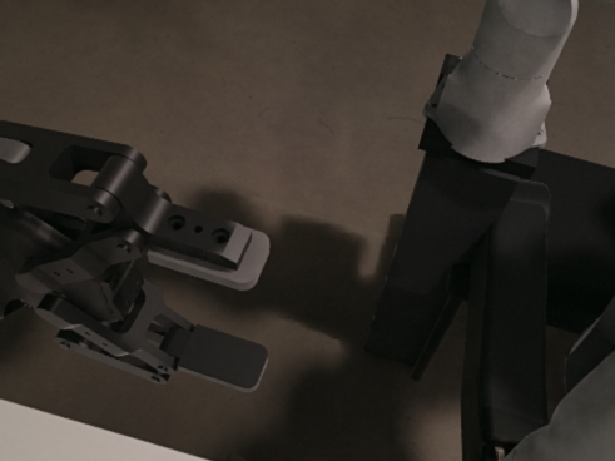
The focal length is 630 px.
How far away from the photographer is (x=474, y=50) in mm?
828

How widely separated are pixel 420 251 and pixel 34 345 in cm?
91.4

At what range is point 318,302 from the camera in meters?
1.552

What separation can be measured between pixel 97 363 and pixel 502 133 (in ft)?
3.368

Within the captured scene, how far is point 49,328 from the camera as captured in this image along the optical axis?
4.809 ft

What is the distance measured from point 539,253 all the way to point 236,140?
1092mm

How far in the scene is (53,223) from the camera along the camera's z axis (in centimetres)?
24.1

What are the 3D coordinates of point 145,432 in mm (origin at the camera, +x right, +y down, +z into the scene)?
(-345, 432, 1339)

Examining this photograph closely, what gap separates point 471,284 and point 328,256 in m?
0.623

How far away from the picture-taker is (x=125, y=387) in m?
1.394

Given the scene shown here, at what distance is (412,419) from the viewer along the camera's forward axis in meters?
1.392

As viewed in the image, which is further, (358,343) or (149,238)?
(358,343)

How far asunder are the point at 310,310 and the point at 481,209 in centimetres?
65.5

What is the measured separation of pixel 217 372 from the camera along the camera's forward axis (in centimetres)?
28.6

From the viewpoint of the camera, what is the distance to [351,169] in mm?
1816

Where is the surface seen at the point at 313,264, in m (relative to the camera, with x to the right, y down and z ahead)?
(0.016, 0.089, 1.616)

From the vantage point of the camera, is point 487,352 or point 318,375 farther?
point 318,375

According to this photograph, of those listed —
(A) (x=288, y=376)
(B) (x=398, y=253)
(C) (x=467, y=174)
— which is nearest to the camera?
(C) (x=467, y=174)

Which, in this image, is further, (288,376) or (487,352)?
(288,376)

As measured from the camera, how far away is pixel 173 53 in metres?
2.062

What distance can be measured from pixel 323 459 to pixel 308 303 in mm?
378

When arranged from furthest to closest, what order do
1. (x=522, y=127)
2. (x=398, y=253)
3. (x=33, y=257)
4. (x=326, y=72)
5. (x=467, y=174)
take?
1. (x=326, y=72)
2. (x=398, y=253)
3. (x=467, y=174)
4. (x=522, y=127)
5. (x=33, y=257)

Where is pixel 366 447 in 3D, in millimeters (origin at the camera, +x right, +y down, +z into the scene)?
(128, 471, 1348)
